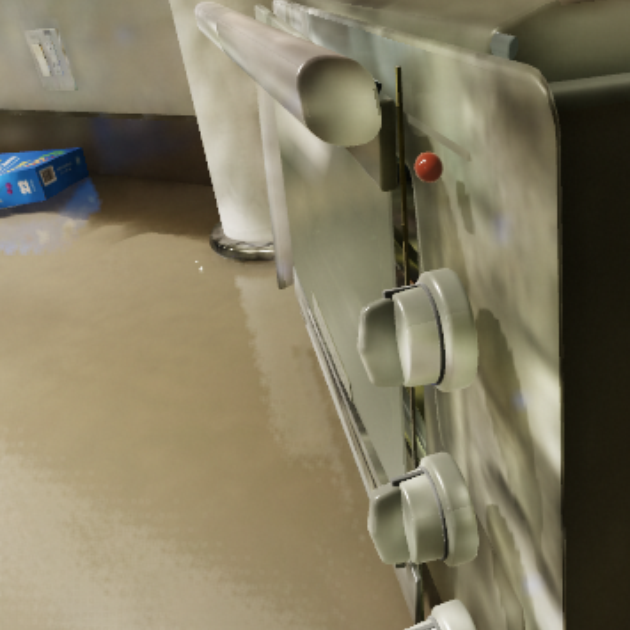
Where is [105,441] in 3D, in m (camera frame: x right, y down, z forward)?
(-0.155, 0.094, 0.517)

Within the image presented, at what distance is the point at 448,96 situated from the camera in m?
0.168

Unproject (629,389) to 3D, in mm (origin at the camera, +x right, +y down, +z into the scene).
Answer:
(88, 21, 177)

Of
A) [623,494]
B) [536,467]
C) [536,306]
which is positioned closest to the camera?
[536,306]

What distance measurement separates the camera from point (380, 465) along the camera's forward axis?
31.8 centimetres

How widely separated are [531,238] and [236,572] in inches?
12.23

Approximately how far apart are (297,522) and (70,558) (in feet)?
0.456

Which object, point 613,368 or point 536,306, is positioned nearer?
point 536,306

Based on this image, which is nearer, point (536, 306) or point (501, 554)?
point (536, 306)

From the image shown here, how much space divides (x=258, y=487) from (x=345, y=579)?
97mm

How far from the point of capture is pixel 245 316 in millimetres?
648

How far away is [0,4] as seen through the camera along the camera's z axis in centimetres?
117.8

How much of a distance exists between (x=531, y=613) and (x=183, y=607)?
0.757 feet

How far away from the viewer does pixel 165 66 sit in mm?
993

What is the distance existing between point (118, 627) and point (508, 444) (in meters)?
0.277

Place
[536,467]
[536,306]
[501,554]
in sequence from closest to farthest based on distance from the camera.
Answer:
[536,306] < [536,467] < [501,554]

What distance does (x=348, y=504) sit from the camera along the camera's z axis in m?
0.414

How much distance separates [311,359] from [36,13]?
35.99 inches

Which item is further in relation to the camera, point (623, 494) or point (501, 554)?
point (501, 554)

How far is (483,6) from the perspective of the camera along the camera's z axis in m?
0.168

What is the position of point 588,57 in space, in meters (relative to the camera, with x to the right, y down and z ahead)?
(0.067, -0.063, 0.152)

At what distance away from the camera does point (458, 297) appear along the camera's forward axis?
16.6 cm

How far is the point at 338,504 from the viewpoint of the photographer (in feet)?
1.363
